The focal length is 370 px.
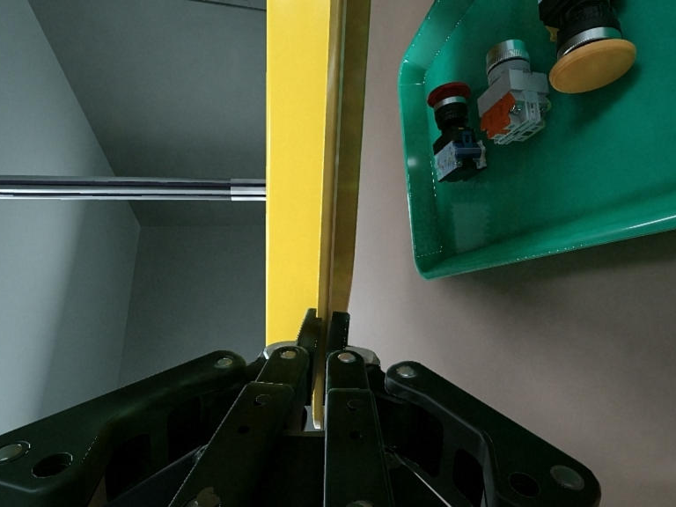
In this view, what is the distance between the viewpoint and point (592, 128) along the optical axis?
0.20 m

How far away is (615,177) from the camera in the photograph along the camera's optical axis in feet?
0.62

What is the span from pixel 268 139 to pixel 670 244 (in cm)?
19.3

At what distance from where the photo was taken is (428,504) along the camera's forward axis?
70mm

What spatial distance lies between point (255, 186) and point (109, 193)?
0.33 metres

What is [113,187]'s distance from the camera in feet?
2.98

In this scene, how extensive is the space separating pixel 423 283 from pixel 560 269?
0.21 m

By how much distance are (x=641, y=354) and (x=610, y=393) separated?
33mm

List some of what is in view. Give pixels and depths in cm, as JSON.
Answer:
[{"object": "push button", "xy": [449, 151], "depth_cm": 30.7}]

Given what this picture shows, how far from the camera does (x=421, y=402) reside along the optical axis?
0.10 meters

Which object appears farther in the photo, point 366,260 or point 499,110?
point 366,260

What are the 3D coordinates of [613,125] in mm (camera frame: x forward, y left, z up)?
(191, -150, 70)

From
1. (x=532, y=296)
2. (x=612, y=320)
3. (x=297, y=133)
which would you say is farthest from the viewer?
(x=532, y=296)

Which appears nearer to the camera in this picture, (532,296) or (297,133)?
(297,133)

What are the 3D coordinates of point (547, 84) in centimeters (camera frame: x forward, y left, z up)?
(23.6, -13.9, 11.2)

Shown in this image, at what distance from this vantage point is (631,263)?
7.32 inches

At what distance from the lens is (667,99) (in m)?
0.16

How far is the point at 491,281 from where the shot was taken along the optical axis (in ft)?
1.01
